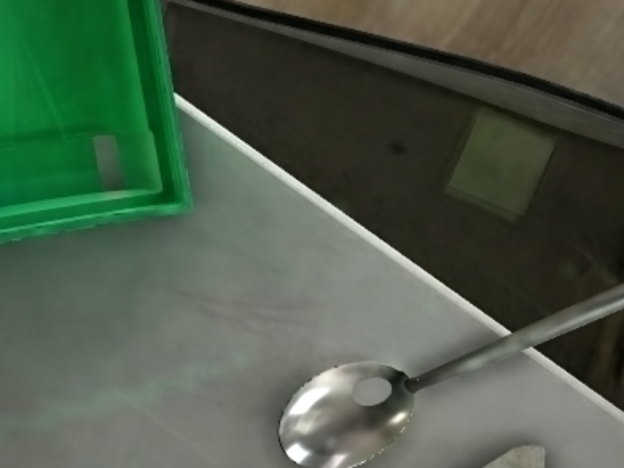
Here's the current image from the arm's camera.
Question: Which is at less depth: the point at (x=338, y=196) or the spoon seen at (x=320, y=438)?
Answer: spoon seen at (x=320, y=438)

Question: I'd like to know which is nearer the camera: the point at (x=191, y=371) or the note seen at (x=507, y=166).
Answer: point at (x=191, y=371)

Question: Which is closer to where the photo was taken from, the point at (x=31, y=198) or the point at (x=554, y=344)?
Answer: point at (x=31, y=198)

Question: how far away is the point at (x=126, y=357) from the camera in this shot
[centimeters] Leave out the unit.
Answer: 27.6

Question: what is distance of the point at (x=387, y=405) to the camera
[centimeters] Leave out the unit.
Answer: 27.7

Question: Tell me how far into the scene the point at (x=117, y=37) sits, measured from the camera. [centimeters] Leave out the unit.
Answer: 25.5

